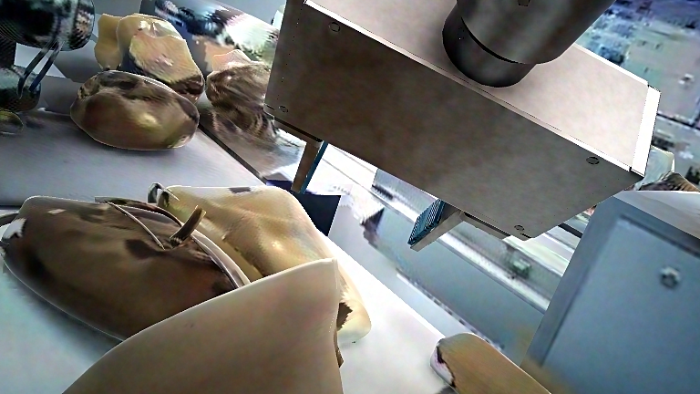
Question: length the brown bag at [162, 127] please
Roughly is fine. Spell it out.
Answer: thirty-one centimetres

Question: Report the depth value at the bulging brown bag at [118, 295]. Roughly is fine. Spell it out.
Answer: eighty-two centimetres

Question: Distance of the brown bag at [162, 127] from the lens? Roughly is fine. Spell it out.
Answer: one hundred forty-nine centimetres

